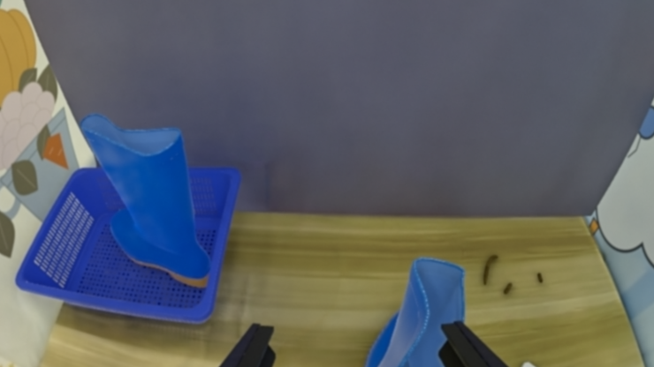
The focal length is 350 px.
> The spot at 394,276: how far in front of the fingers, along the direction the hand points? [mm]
342 millimetres
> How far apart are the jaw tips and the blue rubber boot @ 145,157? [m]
0.261 metres
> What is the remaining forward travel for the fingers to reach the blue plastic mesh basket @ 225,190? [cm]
37.2 centimetres
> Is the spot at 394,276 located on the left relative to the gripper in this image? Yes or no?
no
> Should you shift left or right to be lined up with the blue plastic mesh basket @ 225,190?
left
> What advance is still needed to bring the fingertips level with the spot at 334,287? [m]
0.325 metres
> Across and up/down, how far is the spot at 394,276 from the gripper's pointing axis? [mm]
right: 76 millimetres / down: 67 millimetres
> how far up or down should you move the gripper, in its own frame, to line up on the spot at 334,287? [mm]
down: 77 millimetres
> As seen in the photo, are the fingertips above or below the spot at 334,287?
below
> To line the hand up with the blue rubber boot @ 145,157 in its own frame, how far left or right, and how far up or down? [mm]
left: 203 millimetres / up: 109 millimetres
